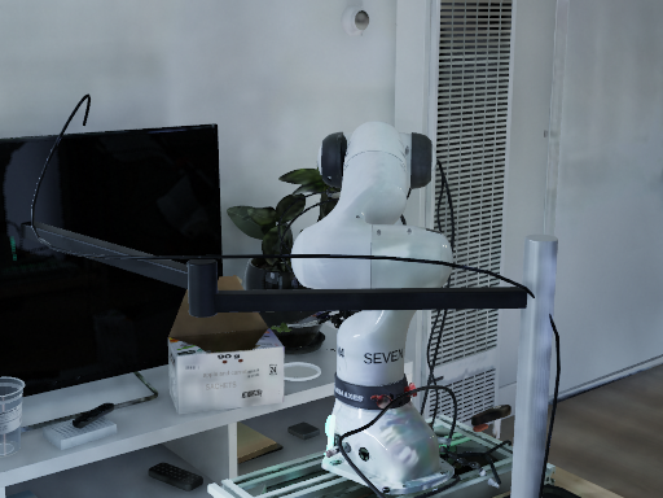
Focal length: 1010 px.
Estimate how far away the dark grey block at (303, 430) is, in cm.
282.8
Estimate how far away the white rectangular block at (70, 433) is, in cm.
208.0
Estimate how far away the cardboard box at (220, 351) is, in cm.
231.0
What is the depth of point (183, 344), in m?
2.302
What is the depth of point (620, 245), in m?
4.016
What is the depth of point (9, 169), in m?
2.153
